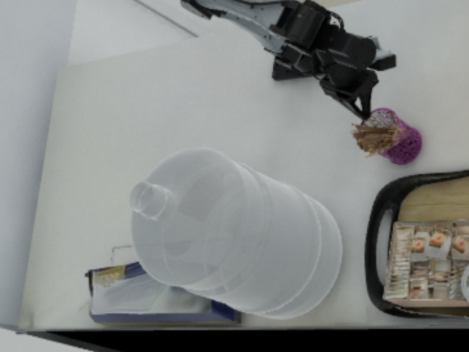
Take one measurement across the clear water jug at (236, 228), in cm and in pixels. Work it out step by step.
True span ≈ 25.5 cm
Edges: (205, 296), (262, 173)
Apparent span = sqrt((262 - 205)^2 + (296 - 173)^2) = 136 px
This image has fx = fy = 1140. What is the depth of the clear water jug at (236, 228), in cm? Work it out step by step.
Depth = focal length * true span / apparent span = 1140 * 25.5 / 136 = 213.8 cm
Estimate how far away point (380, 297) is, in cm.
216.3
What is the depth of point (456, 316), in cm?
206.4
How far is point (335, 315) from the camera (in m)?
2.25
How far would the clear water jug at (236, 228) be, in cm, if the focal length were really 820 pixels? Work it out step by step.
Depth = focal length * true span / apparent span = 820 * 25.5 / 136 = 153.8 cm
